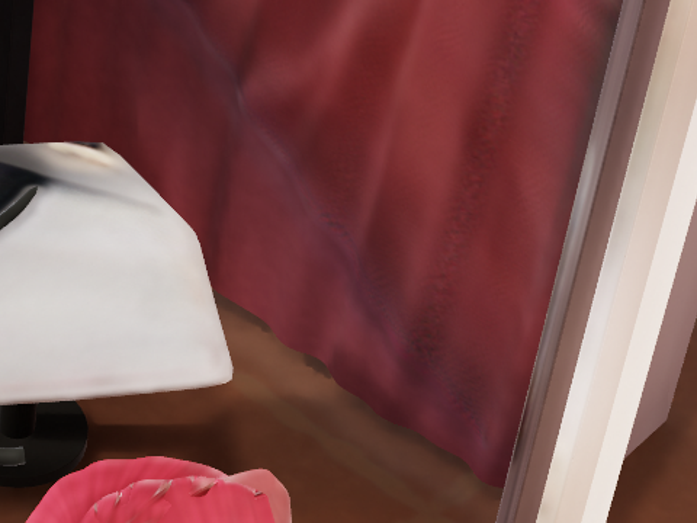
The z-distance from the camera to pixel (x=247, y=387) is 2.88 m.
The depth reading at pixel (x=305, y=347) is 2.87 m.
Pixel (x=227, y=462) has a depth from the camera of 2.80 m.
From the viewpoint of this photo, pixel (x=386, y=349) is 2.78 m away.
